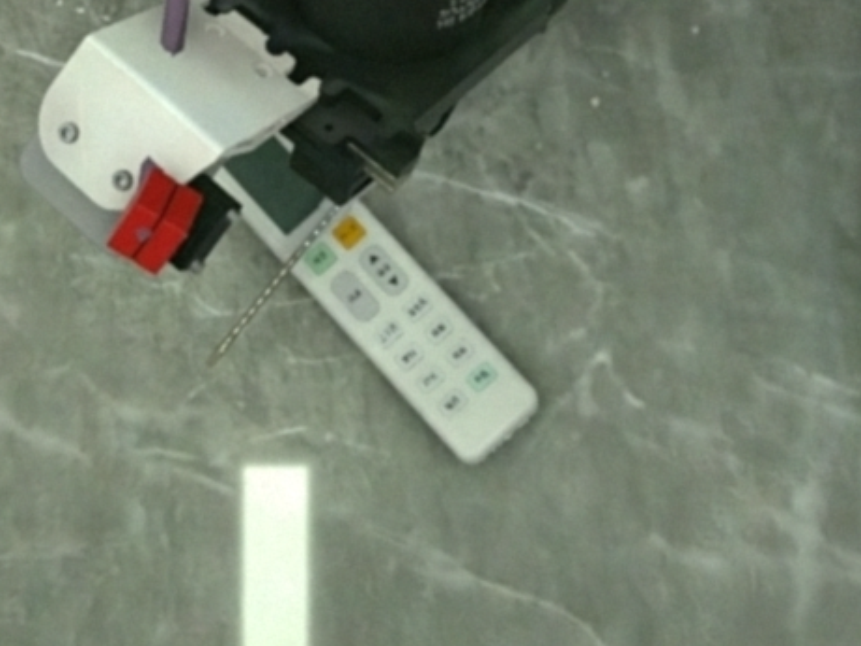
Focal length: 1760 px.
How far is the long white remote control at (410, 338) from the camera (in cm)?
62.9
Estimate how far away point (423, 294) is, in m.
0.62
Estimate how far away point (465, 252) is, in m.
0.64
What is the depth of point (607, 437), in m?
0.62
